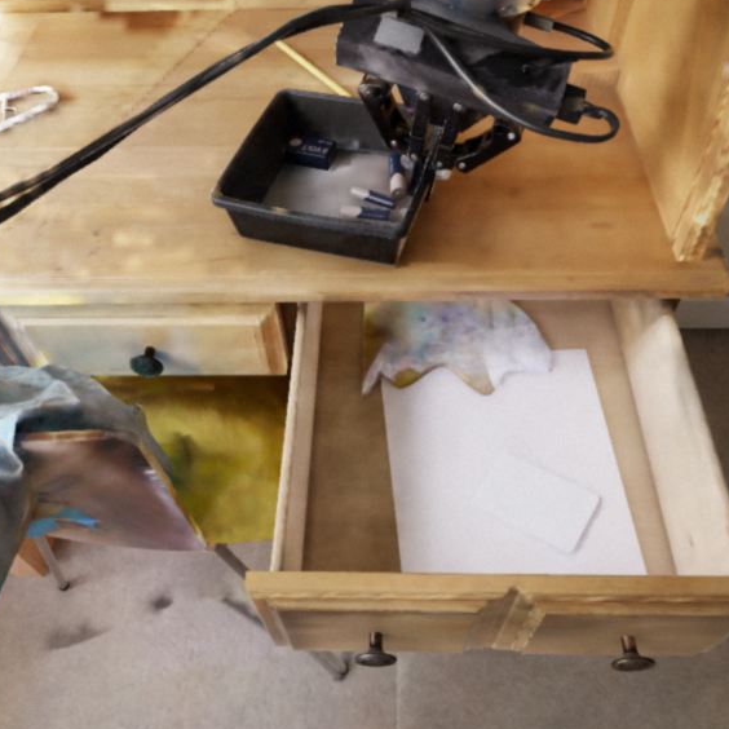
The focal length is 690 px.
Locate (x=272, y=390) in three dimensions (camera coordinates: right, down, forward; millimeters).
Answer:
(-113, 33, 839)

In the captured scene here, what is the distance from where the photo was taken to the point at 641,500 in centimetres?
61.5

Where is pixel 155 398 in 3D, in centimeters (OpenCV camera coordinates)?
(-24.5, 4.0, 80.4)

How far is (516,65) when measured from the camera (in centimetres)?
39.5

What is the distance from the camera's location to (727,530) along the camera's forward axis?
0.492 meters

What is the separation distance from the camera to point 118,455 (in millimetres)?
483

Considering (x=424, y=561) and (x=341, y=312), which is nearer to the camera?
(x=424, y=561)

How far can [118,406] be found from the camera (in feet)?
1.881

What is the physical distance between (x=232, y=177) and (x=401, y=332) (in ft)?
0.793

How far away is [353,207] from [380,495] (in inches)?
10.22

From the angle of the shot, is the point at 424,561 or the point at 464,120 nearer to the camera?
the point at 464,120

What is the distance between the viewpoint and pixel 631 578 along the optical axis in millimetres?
455

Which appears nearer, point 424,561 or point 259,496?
point 424,561

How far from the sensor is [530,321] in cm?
73.3

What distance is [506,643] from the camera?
0.547 meters

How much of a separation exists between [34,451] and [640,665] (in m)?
0.446

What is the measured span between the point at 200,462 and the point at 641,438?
17.89 inches

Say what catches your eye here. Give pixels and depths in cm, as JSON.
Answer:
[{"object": "wooden chair", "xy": [71, 469], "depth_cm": 49.9}, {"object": "open desk drawer", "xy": [655, 394], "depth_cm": 62.4}, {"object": "white paper", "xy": [560, 429], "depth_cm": 65.8}, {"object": "thin bent white cord", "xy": [1, 96], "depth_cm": 74.0}, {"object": "white card", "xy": [569, 515], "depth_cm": 60.2}]
